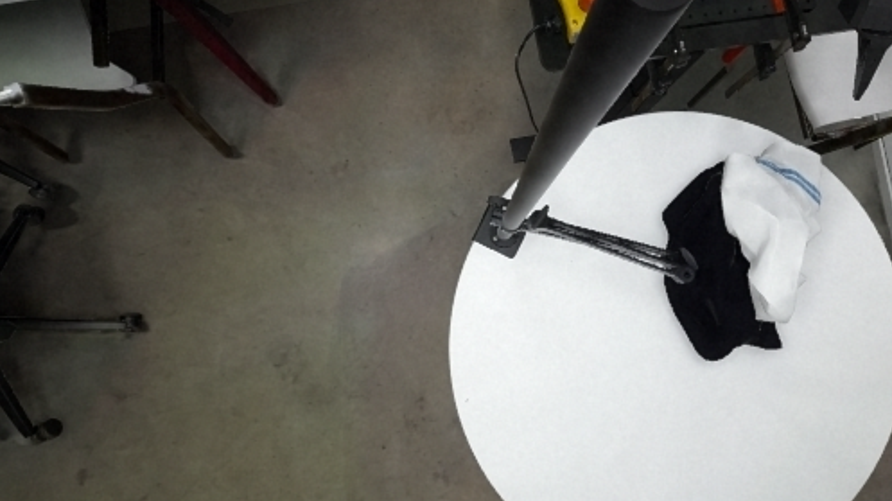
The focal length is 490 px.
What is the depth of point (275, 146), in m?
1.56
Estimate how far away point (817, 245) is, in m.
0.95
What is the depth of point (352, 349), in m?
1.57
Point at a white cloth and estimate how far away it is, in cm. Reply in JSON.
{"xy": [765, 228], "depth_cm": 81.0}
